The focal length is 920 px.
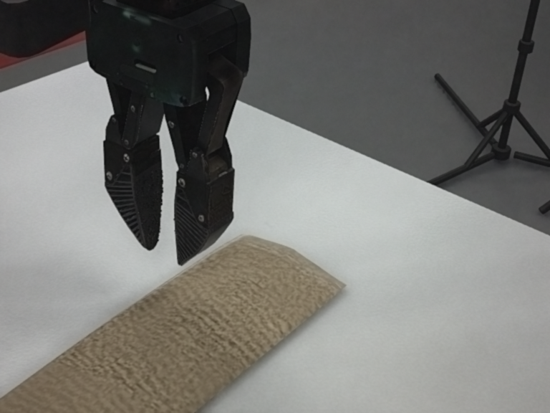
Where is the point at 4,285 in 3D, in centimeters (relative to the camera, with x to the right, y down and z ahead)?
(-18.3, 5.3, 62.1)

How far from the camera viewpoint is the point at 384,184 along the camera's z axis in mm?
776

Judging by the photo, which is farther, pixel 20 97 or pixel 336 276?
pixel 20 97

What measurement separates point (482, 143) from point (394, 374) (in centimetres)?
188.7

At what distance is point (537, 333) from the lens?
2.048 feet

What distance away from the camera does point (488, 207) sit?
7.459 feet

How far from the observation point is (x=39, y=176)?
0.742m

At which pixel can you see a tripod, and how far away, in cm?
[508,108], 238.5 cm

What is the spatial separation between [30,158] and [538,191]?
1.821 meters

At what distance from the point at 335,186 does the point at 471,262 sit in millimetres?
137

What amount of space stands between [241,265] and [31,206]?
0.181 m

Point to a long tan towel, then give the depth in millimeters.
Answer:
[180, 328], 576 millimeters

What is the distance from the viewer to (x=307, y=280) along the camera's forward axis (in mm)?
637

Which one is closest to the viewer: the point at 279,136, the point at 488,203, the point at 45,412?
the point at 45,412

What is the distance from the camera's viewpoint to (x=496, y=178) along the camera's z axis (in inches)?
94.39

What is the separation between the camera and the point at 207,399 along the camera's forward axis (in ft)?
1.774

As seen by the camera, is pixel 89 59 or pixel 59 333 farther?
pixel 59 333

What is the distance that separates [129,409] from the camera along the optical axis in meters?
0.520

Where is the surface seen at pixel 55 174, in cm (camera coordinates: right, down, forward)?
(-17.8, -2.6, 74.6)
